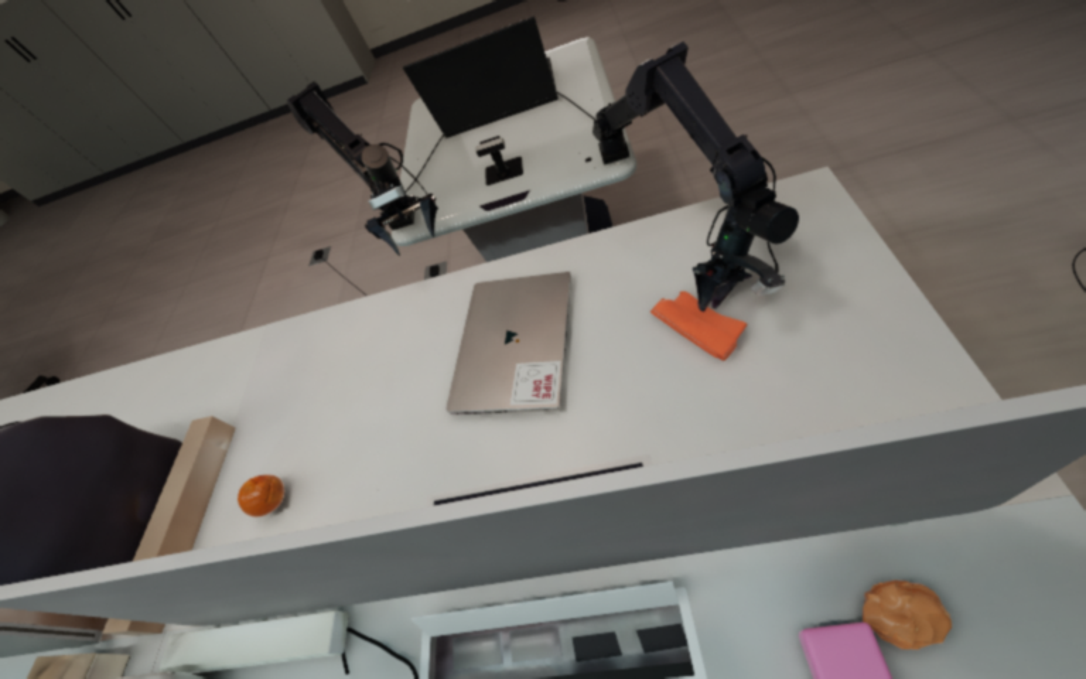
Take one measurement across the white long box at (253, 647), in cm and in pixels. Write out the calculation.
Physical size ≈ 6.3 cm
Endpoints: (251, 622), (256, 664)
Size in pixels = √((256 - 251)² + (664 - 622)²) = 42 px
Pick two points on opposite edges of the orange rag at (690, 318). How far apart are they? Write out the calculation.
Physical size ≈ 15.4 cm
Endpoints: (659, 302), (736, 343)
Size in pixels = √((736 - 659)² + (343 - 302)²) = 87 px
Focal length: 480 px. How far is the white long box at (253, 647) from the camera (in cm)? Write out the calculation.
Distance from the camera = focal length · physical size / size in pixels = 480 · 6.3 / 42 = 72.0 cm
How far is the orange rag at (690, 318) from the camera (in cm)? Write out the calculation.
Distance from the camera = focal length · physical size / size in pixels = 480 · 15.4 / 87 = 85.0 cm
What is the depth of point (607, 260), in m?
1.040
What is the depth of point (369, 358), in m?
1.083
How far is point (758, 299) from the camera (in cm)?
87.8
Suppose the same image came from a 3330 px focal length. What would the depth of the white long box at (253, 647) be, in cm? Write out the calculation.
Distance from the camera = focal length · physical size / size in pixels = 3330 · 6.3 / 42 = 499.5 cm
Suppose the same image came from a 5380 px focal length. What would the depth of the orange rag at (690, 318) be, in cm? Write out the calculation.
Distance from the camera = focal length · physical size / size in pixels = 5380 · 15.4 / 87 = 952.3 cm
